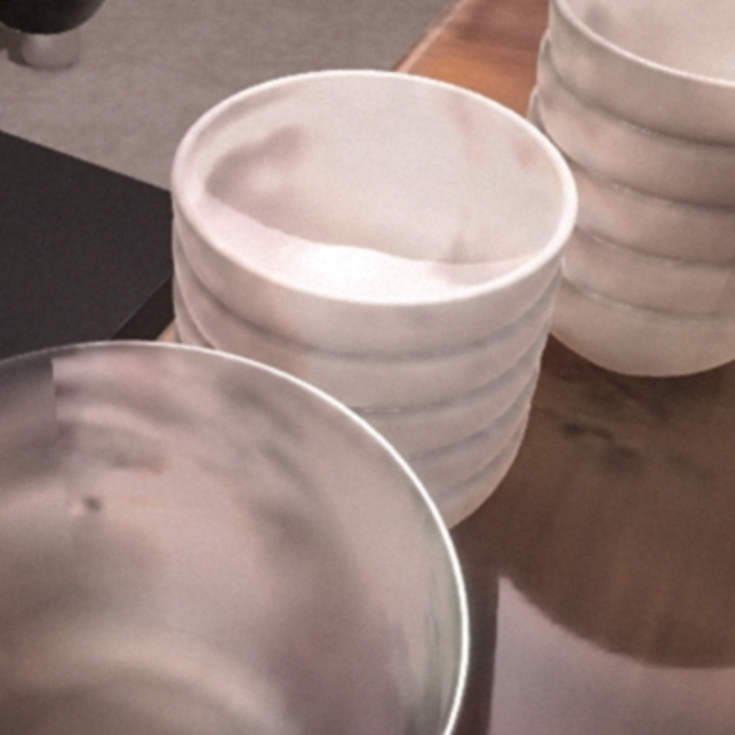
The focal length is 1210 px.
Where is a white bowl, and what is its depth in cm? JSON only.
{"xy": [419, 215], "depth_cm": 40.2}
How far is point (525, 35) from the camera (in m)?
0.70
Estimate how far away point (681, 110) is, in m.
0.38
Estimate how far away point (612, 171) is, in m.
0.40
